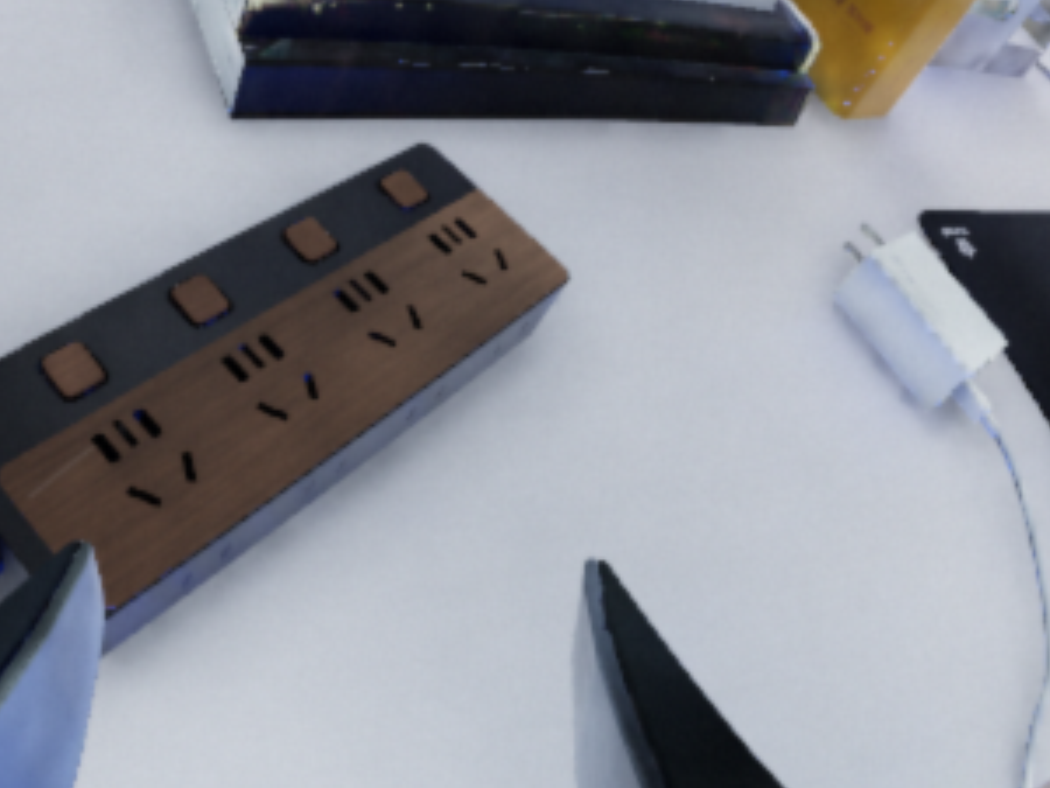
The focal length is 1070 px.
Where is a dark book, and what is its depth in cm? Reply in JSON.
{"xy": [712, 96], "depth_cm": 47.2}
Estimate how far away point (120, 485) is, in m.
0.232
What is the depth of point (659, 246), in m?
0.412
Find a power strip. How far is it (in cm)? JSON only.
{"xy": [173, 481], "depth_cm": 23.8}
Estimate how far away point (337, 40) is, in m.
0.376
